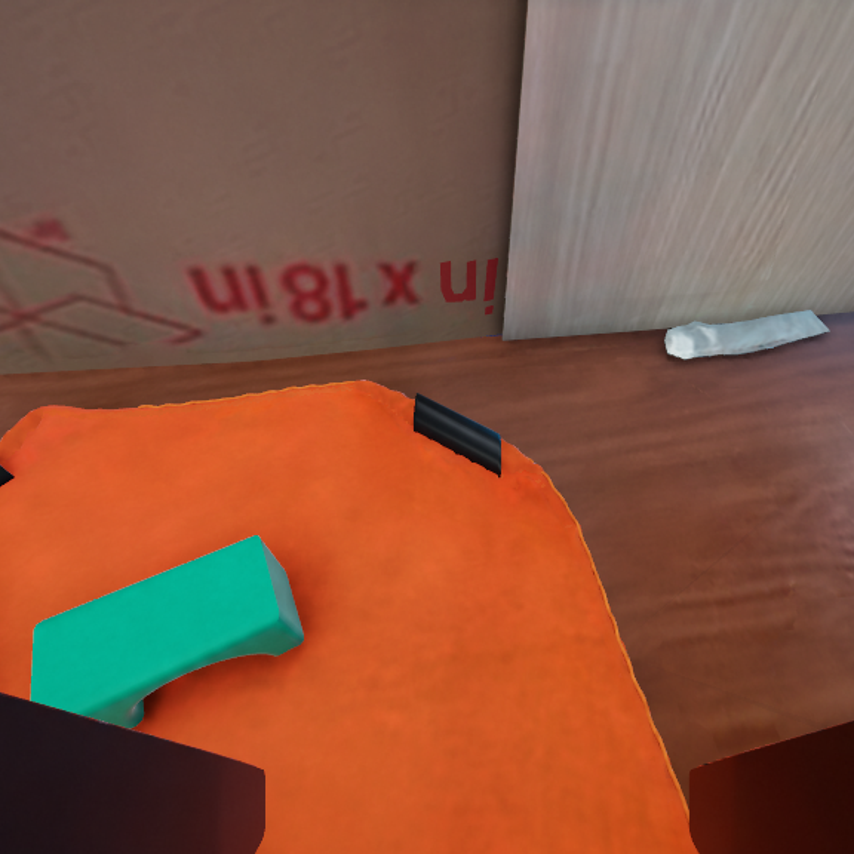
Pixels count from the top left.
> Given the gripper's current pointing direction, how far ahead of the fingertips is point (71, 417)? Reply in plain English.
Projected onto the approach axis, the distance from the fingertips to point (71, 417) comes to 0.132 m.
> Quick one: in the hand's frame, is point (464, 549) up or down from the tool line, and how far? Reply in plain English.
The TCP, moving up or down in the tool frame to center on point (464, 549), needs to go 0.016 m up.
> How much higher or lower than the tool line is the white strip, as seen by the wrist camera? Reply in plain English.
In the tool frame, the up-or-down offset from the tool line to the white strip is 0.122 m up.
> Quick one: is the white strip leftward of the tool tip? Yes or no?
no
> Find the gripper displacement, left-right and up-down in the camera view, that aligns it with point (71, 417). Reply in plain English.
Lining up the fingers on point (71, 417) means moving them 0.191 m to the left and 0.070 m up.
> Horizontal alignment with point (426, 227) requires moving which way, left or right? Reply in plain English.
The side of the gripper that point (426, 227) is on is the left.
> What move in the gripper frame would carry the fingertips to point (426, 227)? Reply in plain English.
The fingertips will meet point (426, 227) after a gripper-frame move of 0.025 m to the left, 0.161 m up and 0.135 m forward.
